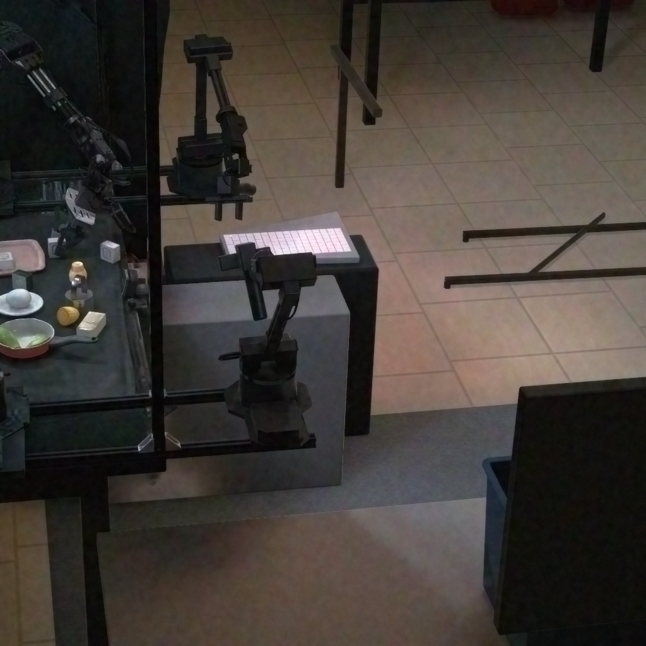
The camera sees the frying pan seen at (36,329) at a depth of 3.1 m.
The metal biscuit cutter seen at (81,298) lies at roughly 3.2 m from the camera.
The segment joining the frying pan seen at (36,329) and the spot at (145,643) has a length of 0.9 m.
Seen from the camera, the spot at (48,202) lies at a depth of 3.6 m.
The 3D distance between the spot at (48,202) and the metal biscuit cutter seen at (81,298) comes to 0.4 m.
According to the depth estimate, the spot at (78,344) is 3.1 m from the camera.
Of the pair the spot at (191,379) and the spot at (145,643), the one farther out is the spot at (191,379).
